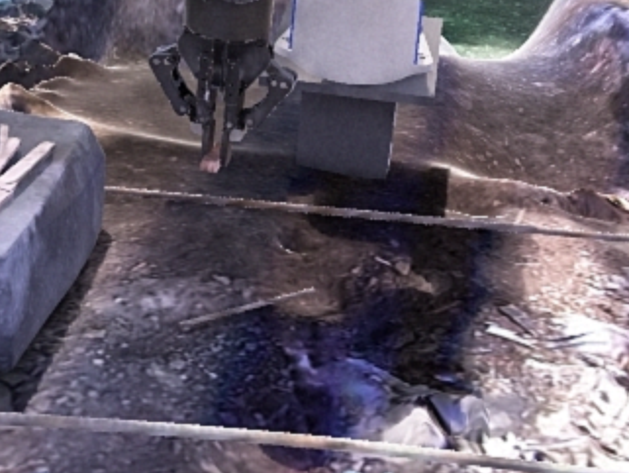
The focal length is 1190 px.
Please determine whether the spot at pixel (x=2, y=322) is closer to the camera than the spot at pixel (x=398, y=95).
Options: No | Yes
Answer: Yes
How far does the camera sit from the spot at pixel (x=318, y=4)?
Options: 1.35 m | 2.07 m
Answer: 1.35 m
Could you work out the distance between the spot at pixel (x=206, y=18) and the spot at pixel (x=96, y=203)?
Options: 0.45 m | 0.28 m
Answer: 0.28 m
Farther one, the spot at pixel (x=42, y=128) or the spot at pixel (x=206, y=18)?
Options: the spot at pixel (x=206, y=18) | the spot at pixel (x=42, y=128)
Answer: the spot at pixel (x=42, y=128)
Can you tell how far the spot at pixel (x=273, y=71) is from the camera?
Options: 2.22 m | 1.04 m
Answer: 1.04 m
